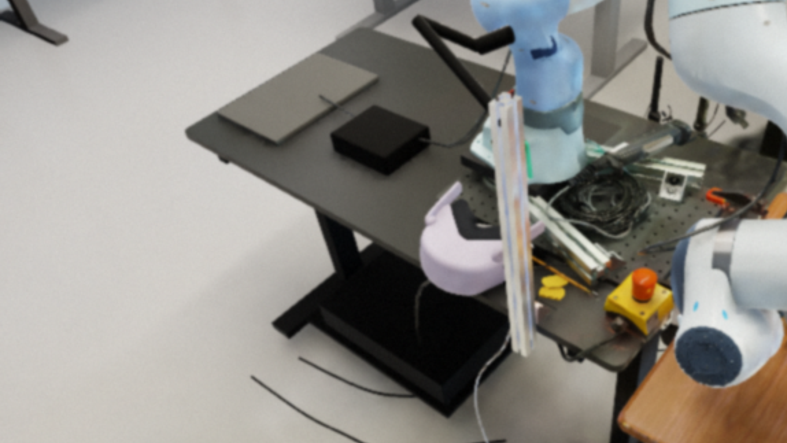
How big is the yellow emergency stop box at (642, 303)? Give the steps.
Physical span: about 10.1 cm
Opposite edges: (615, 331), (660, 286)
Span in the image = sqrt((660 - 615)^2 + (331 - 286)^2) = 64 px
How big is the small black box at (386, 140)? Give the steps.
Physical span: about 17.5 cm
Opposite edges: (345, 122), (416, 154)
Span in the image = sqrt((416 - 345)^2 + (154 - 122)^2) = 78 px
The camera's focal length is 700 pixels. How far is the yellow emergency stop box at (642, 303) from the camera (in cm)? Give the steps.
Distance from the camera = focal length * physical span / span in the image = 700 * 10.1 / 64 = 110.5 cm
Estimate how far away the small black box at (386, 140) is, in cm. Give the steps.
Distance from the camera = focal length * physical span / span in the image = 700 * 17.5 / 78 = 157.1 cm
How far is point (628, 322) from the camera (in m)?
1.07
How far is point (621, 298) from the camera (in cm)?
107.5
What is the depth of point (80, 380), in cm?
213.6
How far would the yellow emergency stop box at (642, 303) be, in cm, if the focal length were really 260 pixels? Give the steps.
Distance from the camera = focal length * physical span / span in the image = 260 * 10.1 / 64 = 41.0 cm
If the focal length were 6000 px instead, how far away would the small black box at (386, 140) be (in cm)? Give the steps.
Distance from the camera = focal length * physical span / span in the image = 6000 * 17.5 / 78 = 1346.2 cm
